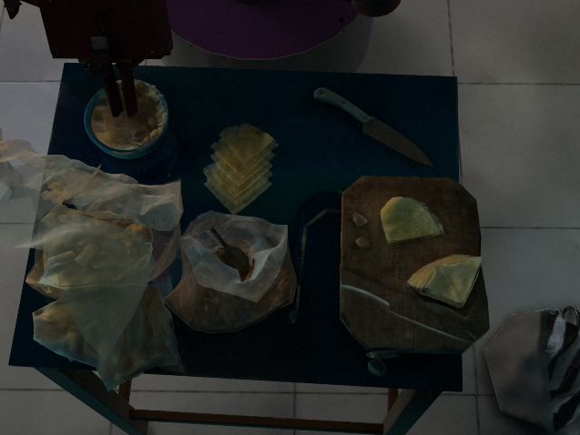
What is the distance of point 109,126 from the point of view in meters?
1.173

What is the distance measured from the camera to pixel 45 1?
105.9 cm

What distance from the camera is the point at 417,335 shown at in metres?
1.029

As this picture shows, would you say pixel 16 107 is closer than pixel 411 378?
No

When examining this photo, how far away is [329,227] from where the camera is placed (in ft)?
3.761

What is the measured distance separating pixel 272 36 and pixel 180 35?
20.2 centimetres

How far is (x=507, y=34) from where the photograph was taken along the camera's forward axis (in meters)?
2.167

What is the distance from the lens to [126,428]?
1658mm

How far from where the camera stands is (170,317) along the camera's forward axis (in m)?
1.070

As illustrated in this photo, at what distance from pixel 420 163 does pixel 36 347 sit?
590 millimetres

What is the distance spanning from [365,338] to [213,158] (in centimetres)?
35.4

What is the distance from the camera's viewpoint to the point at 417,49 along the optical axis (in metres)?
2.152

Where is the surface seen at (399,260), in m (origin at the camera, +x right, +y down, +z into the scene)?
(0.143, 0.057, 1.069)

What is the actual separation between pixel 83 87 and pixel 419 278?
1.919ft

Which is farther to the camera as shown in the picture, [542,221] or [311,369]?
[542,221]

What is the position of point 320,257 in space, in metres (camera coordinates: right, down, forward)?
(0.043, 0.055, 1.130)

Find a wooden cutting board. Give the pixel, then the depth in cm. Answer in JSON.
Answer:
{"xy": [384, 311], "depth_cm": 104.1}

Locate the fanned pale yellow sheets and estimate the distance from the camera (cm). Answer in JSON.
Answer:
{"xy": [244, 141], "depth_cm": 119.8}

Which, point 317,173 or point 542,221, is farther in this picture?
point 542,221
